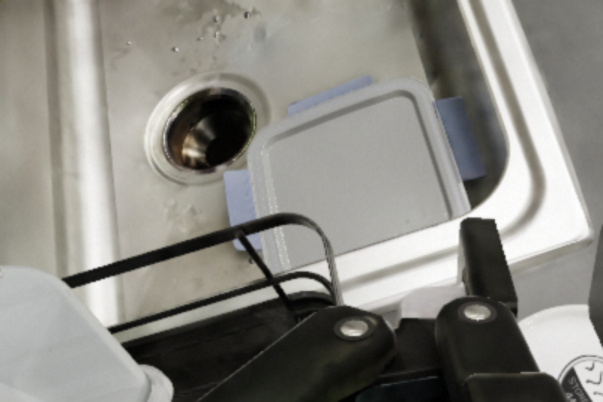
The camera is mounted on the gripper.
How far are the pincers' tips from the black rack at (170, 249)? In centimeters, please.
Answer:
25.2 centimeters
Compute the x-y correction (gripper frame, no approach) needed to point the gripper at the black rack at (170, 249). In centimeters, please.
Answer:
left 13.6 centimeters and down 9.1 centimeters
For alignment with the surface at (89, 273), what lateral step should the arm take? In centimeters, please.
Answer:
left 17.5 centimeters
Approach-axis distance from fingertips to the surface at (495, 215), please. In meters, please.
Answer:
0.299 meters
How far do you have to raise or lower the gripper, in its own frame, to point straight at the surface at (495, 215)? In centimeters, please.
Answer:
down 11.8 centimeters
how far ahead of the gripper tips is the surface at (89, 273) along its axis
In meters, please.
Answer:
0.190 meters
